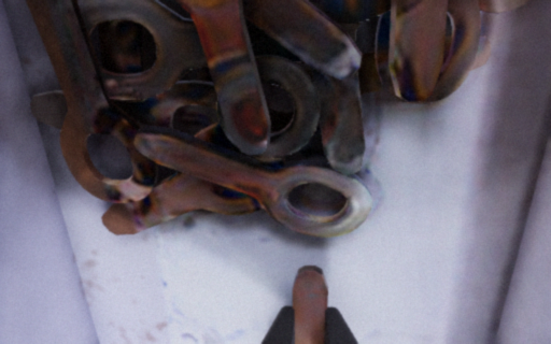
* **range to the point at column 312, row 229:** 0.099 meters.
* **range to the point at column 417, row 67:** 0.070 meters.
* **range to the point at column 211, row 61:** 0.074 meters.
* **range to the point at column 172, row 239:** 0.110 meters.
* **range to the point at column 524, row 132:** 0.091 meters.
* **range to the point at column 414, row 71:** 0.070 meters.
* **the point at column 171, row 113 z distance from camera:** 0.090 meters.
